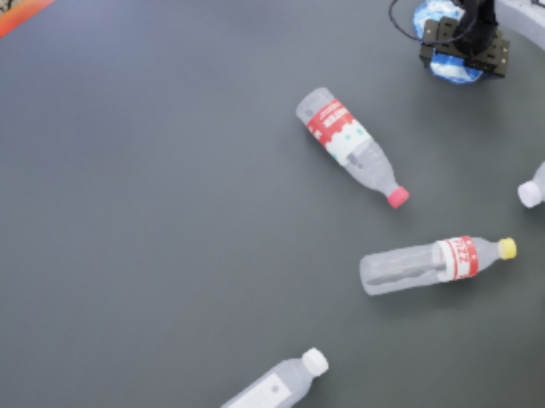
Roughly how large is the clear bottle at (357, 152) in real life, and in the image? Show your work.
Physical span ~ 22.1 cm
Edges: (306, 95), (402, 202)
Span in pixels = sqrt((402 - 306)**2 + (202 - 95)**2) = 144 px
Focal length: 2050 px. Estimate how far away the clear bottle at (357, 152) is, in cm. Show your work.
Depth = focal length * physical span / span in pixels = 2050 * 22.1 / 144 = 314.6 cm
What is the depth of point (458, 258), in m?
3.08
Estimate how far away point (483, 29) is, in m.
3.12
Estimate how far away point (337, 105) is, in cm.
313.8
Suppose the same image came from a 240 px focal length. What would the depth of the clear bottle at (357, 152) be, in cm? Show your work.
Depth = focal length * physical span / span in pixels = 240 * 22.1 / 144 = 36.8 cm
